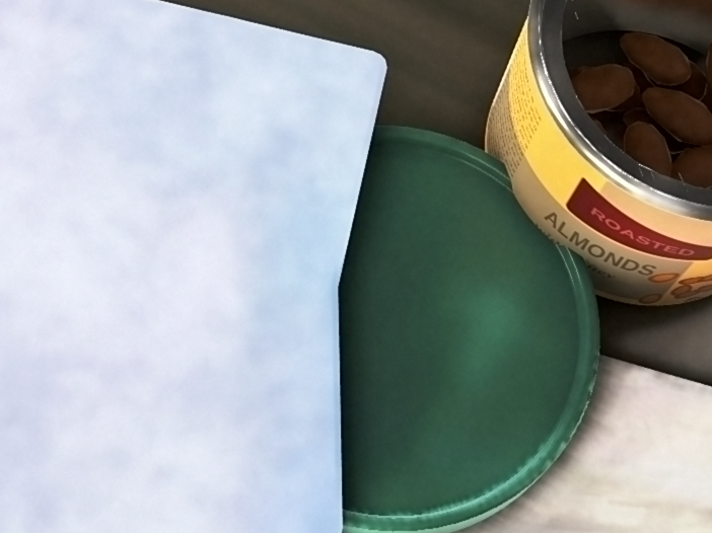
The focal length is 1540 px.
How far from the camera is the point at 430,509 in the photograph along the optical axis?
1.157ft

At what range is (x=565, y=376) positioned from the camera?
36.7 cm

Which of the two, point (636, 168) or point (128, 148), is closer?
point (636, 168)

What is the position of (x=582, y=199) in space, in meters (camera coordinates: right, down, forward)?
(0.052, -0.015, 0.352)

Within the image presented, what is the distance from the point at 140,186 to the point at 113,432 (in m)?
0.060

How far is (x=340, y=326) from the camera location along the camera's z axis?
36.6 centimetres

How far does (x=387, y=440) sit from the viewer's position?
357 mm

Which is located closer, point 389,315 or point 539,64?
point 539,64

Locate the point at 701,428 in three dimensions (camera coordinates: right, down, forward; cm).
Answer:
(8.4, 3.9, 37.9)

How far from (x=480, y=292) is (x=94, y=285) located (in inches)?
3.61

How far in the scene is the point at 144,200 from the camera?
365 mm

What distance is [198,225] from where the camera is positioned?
0.364m

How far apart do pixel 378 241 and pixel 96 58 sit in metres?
0.082

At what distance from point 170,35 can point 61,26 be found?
0.027m

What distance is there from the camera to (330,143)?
0.374 meters

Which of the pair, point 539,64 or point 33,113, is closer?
point 539,64

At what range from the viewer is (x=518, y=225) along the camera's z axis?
0.379 m
